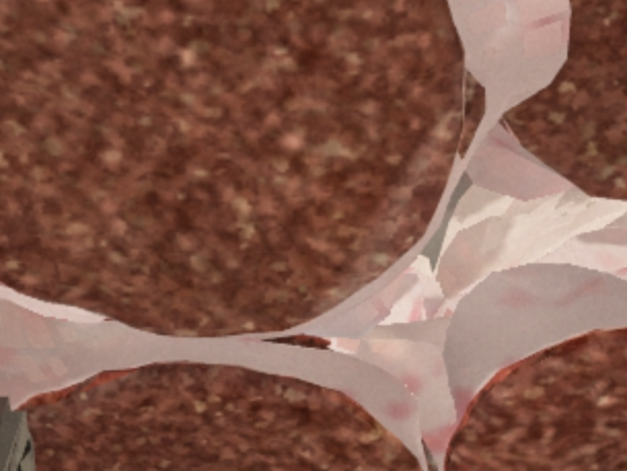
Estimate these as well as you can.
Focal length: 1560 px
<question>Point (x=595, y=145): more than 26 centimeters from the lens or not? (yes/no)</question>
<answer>yes</answer>
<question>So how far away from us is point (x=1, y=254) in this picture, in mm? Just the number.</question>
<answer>339</answer>
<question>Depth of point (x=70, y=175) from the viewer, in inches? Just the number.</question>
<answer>12.8</answer>
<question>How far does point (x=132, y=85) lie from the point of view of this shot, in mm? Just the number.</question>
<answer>312</answer>
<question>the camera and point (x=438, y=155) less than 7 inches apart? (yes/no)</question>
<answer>no</answer>
